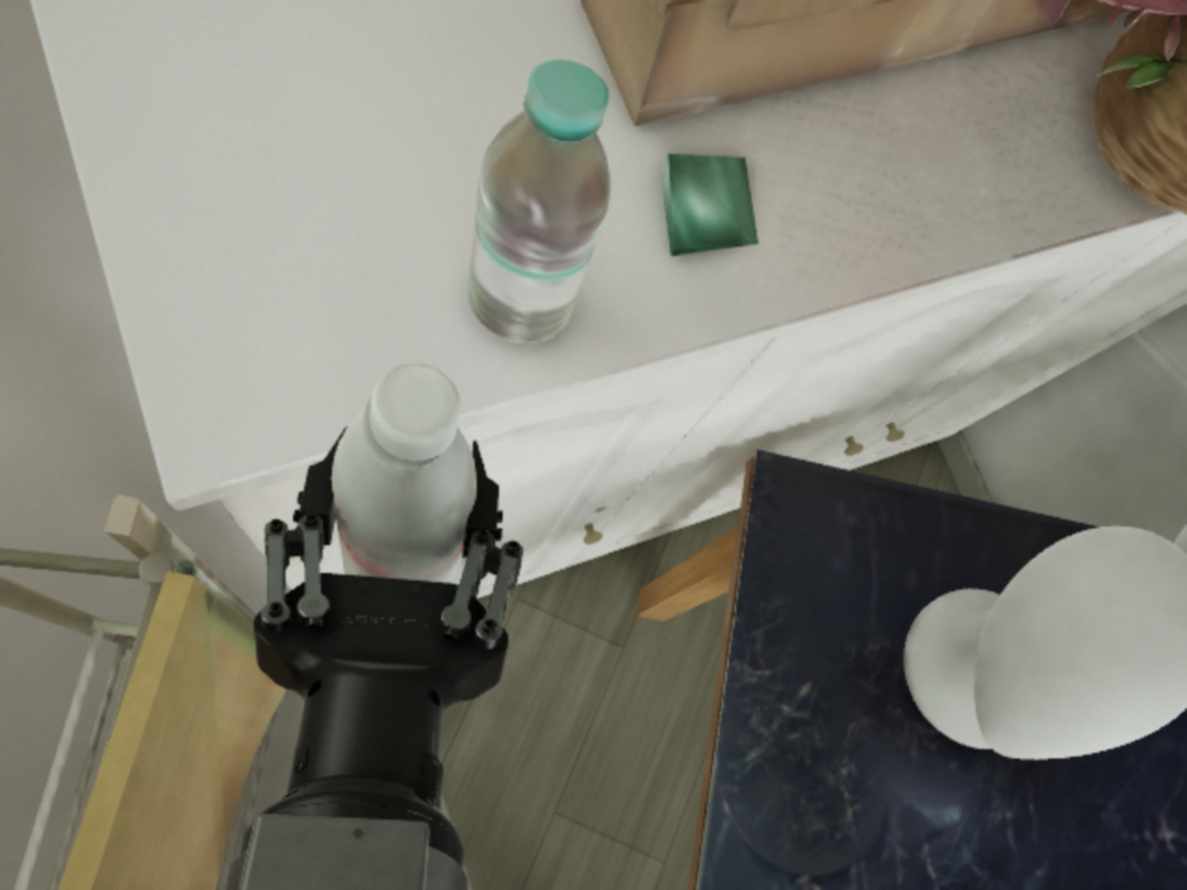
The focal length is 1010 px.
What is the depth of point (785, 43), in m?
0.647
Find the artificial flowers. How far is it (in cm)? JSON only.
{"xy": [1147, 71], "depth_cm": 64.7}
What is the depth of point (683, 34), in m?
0.599
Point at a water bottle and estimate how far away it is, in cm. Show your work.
Pixel: (518, 264)
Opposite edges: (477, 207), (593, 248)
Size in pixels = √((593 - 477)² + (248 - 207)²) = 123 px
True size ≈ 6.3 cm
Depth = focal length · true size / size in pixels = 1010 · 6.3 / 123 = 51.7 cm
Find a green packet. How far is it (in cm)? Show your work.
Pixel: (701, 219)
Opposite edges: (702, 156), (714, 249)
Size in pixels = √((714 - 702)² + (249 - 156)²) = 94 px
True size ≈ 6.3 cm
Depth = focal length · true size / size in pixels = 1010 · 6.3 / 94 = 67.7 cm
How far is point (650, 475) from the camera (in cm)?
109.3
